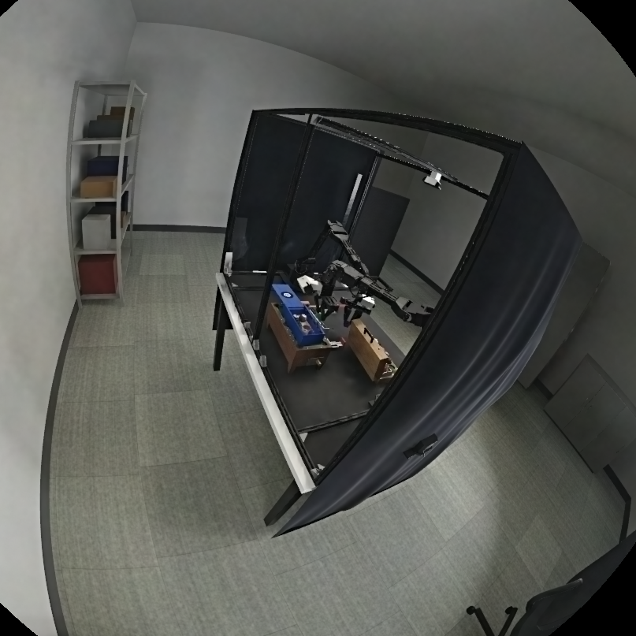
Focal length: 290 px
Looking at the surface at column 473, row 300 and the case at column 366, row 342, what sits nearer the lens is the surface at column 473, row 300.
The pool table at column 285, row 338 sits 107 centimeters from the camera.
The difference in camera distance, the surface at column 259, row 487 minus the surface at column 368, row 389, is 19 centimeters.
Comparing how far the surface at column 237, row 352 and the surface at column 318, row 621 are from the camera, the nearer is the surface at column 318, row 621.
Measured in 3D, the distance from the case at column 366, row 342 to the pool table at column 285, row 338 is 32 centimeters.
